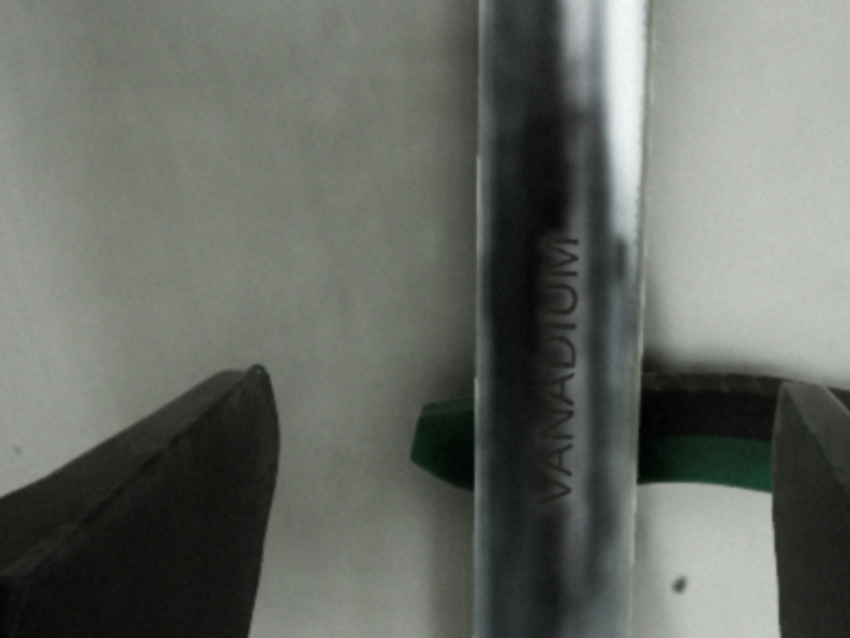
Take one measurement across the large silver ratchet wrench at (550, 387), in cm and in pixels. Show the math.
Actual size ≈ 1.9 cm
Edge pixels: (474, 385), (640, 390)
Size in the image = √((640 − 474)² + (390 − 385)²) = 166 px
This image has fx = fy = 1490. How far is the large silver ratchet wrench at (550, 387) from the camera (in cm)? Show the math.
Distance from the camera = focal length × actual size ÷ size in the image = 1490 × 1.9 ÷ 166 = 17.1 cm
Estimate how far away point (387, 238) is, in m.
0.187
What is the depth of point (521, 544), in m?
0.176
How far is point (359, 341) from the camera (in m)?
0.191
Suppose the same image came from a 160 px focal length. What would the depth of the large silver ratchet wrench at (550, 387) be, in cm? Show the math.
Distance from the camera = focal length × actual size ÷ size in the image = 160 × 1.9 ÷ 166 = 1.8 cm
